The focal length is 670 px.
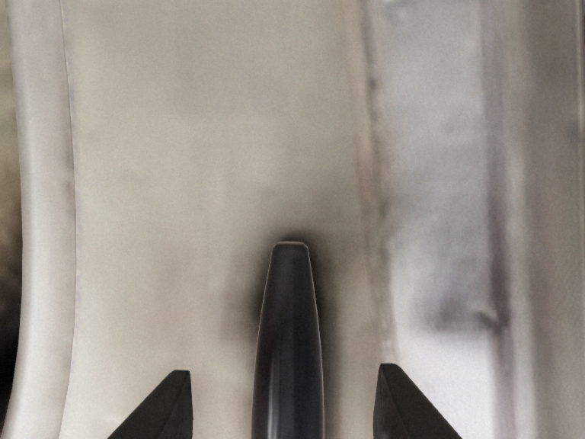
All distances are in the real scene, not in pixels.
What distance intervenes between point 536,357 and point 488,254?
0.02 meters

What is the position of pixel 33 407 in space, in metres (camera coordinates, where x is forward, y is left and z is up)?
(0.136, 0.053, -0.038)

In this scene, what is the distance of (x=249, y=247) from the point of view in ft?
0.41

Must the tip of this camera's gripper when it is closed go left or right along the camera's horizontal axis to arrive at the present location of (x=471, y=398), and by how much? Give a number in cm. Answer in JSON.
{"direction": "right", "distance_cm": 3.6}

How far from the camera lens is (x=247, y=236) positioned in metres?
0.12

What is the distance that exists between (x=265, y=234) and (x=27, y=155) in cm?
4.6

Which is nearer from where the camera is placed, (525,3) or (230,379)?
(525,3)

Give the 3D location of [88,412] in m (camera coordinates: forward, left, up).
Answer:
(0.134, 0.041, -0.039)

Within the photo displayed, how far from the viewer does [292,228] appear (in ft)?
0.41

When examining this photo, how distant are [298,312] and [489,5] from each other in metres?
0.06

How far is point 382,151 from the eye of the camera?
0.395ft

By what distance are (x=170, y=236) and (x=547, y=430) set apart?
80mm

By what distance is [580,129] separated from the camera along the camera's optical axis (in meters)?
0.11

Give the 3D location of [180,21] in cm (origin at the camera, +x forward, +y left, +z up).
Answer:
(11.6, 2.0, 3.4)

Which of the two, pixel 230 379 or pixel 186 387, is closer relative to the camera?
pixel 186 387

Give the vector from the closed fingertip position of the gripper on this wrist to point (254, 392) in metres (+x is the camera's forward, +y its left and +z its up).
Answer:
(0.009, 0.006, -0.002)

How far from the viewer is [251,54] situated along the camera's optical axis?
117 mm

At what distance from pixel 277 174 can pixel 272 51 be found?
2.2 centimetres

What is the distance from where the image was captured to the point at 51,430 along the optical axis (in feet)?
0.45

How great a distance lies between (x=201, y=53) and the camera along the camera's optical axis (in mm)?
117

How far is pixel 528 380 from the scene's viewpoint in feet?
0.41

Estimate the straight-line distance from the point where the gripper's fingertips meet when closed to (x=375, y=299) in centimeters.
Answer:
2.6

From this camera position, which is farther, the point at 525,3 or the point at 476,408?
the point at 476,408

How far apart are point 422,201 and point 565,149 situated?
26 mm
